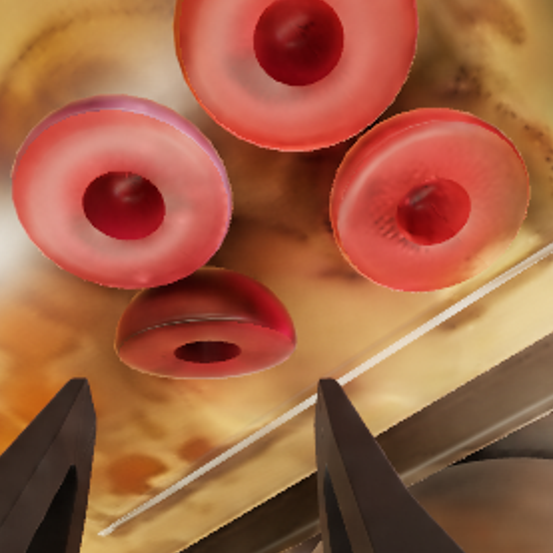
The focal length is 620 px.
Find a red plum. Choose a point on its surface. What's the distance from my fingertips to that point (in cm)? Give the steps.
Where the fingertips would meet: pixel (204, 398), depth ≈ 11.9 cm
Red plum: pixel (144, 172), depth ≈ 9.7 cm
Forward = object depth - fingertip depth = 9.7 - 11.9 = -2.2 cm
Right of the fingertips ≈ -0.8 cm
Down from the fingertips ≈ -4.1 cm
Total distance = √(forward² + right² + down²) = √((-2.2)² + (-0.8)² + (-4.1)²) = 4.7 cm
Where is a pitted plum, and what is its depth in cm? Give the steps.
Location: (212, 304)
Edges: (118, 323), (293, 323)
Span in pixels = 293 - 118 = 175 px
True span ≈ 3.2 cm
Distance = focal length × true span / span in pixels = 620 × 3.2 / 175 = 11.3 cm
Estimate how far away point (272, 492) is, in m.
0.179
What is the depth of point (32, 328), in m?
0.135
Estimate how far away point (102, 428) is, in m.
0.156
